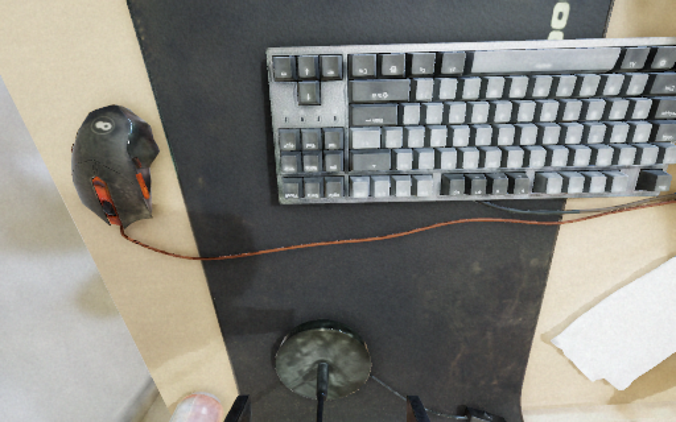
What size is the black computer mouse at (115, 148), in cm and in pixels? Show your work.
Real span ≈ 12.2 cm
Opposite edges: (107, 224), (120, 105)
Apparent span = √((120 − 107)² + (224 − 105)²) = 120 px
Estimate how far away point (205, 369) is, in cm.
36.8
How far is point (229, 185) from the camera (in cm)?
27.2
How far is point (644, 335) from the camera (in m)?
0.334
